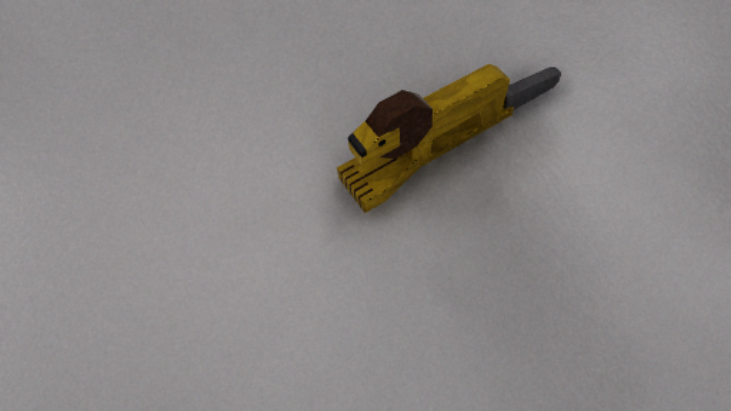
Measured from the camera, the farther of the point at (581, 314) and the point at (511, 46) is the point at (511, 46).
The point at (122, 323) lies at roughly 238 millimetres from the camera.
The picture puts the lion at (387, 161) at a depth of 256 millimetres.
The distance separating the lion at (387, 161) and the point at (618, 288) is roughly 87 millimetres.
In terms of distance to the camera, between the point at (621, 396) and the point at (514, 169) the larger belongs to the point at (514, 169).
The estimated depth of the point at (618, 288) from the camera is 233 millimetres.
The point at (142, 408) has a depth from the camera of 222 millimetres.
